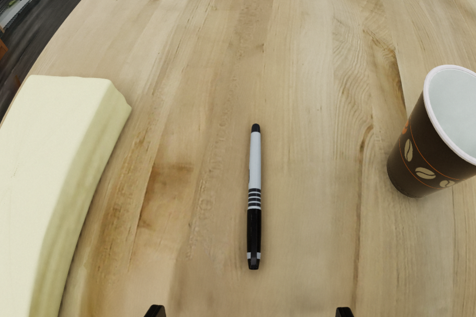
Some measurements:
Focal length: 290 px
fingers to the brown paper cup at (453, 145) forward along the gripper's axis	2 cm.
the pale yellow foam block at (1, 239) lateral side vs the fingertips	Left.
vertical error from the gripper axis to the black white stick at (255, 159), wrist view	7 cm up.
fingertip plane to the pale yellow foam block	3 cm.
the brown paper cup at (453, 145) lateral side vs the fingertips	Right.
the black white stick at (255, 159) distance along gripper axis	12 cm.
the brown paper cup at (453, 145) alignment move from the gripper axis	12 cm right, then 9 cm up.
